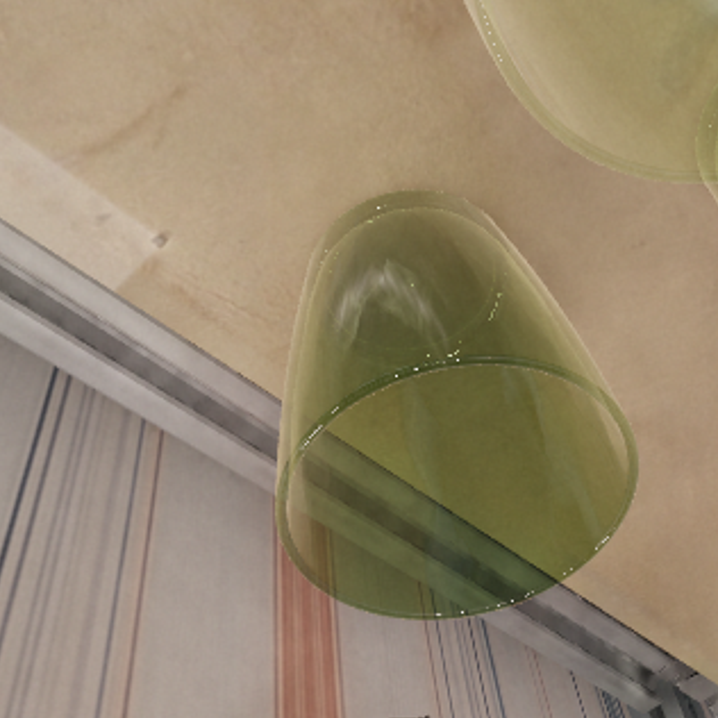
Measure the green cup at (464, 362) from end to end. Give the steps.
Real size: about 10.7 cm
Opposite edges: (448, 620), (474, 204)
Size in the image = sqrt((474 - 448)^2 + (620 - 204)^2) = 417 px
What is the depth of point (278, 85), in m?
0.248
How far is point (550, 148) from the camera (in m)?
0.270
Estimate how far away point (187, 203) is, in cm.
26.3
